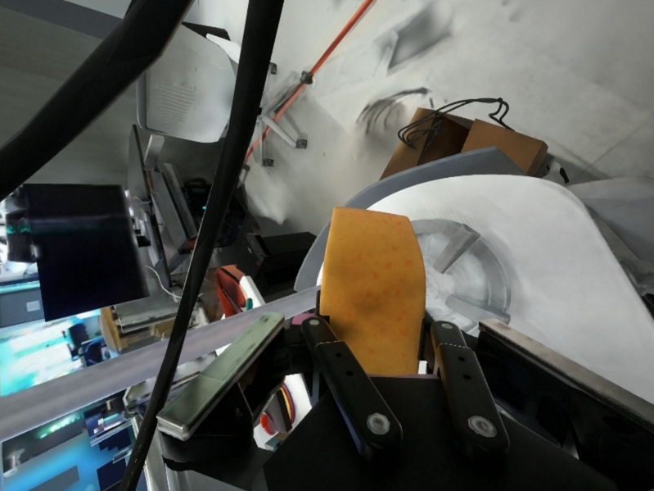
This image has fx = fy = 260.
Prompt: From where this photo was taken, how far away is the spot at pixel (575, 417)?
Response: 8.0 cm

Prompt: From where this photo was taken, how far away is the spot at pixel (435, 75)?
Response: 108.2 cm

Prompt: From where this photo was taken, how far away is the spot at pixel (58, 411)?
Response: 16.4 cm

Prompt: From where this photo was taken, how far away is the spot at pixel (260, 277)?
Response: 138.3 cm

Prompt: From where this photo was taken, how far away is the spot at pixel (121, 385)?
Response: 18.8 cm

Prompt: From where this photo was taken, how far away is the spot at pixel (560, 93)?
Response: 84.0 cm

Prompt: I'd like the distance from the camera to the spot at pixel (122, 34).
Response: 3.2 cm

